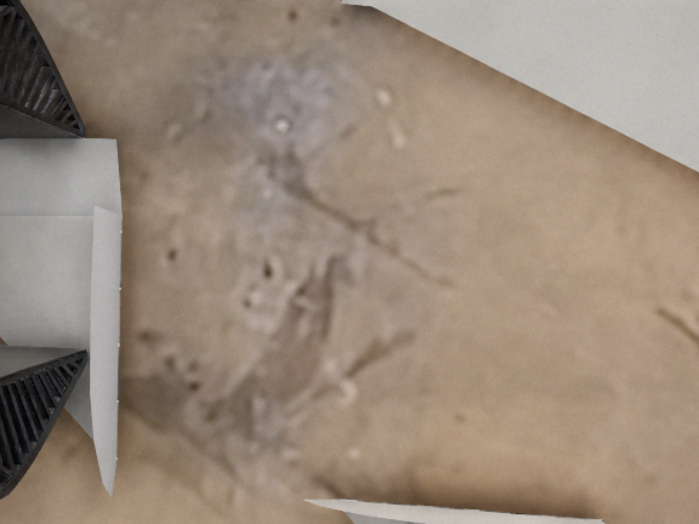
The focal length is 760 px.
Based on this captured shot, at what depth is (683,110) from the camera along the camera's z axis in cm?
18.3

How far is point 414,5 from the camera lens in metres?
0.189

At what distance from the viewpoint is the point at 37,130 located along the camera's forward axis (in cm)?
17.5

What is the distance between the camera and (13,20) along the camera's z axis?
0.154m

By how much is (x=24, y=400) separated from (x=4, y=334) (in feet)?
0.128

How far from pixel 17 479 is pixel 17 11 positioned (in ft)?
0.319

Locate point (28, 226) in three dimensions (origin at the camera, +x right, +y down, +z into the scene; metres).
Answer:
(-0.082, -0.009, 0.192)

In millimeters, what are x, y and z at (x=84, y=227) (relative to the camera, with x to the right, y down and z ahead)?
(-67, -9, 191)

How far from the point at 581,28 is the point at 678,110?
0.030 meters

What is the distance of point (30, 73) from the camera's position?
0.163m

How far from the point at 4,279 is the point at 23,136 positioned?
37mm

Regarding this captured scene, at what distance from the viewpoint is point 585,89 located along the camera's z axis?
18.5cm

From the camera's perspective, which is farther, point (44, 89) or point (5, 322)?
point (5, 322)

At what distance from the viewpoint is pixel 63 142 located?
187 mm

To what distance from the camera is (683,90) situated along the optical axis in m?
0.183
